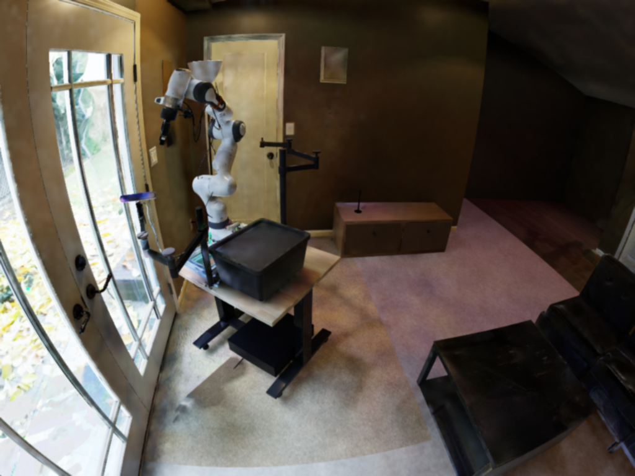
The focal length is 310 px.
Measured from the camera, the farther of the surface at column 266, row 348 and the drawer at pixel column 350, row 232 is the drawer at pixel column 350, row 232.
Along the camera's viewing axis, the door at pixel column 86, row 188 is 3ft out.
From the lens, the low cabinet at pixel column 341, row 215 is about 10ft away.
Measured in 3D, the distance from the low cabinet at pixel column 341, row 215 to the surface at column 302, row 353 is 5ft.
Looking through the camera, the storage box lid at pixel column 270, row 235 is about 5ft away.
